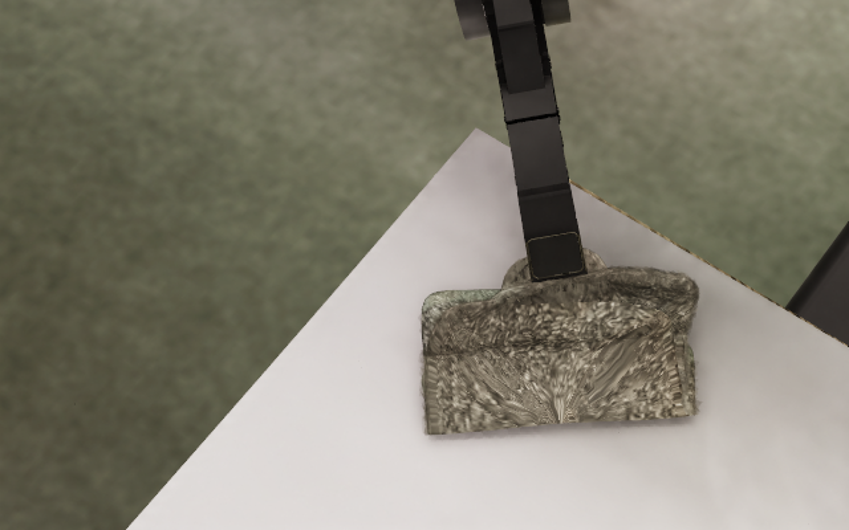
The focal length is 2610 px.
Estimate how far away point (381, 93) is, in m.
2.14
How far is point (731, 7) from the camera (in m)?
2.18
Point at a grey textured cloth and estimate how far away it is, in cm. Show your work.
Position in the image: (537, 359)
Endpoints: (423, 347), (692, 328)
Size in the image = sqrt((692 - 423)**2 + (347 - 328)**2) = 270 px
True size ~ 13.1 cm
Distance from the camera = focal length * true size / size in the image = 2610 * 13.1 / 270 = 126.6 cm
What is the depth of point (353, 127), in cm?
212.5
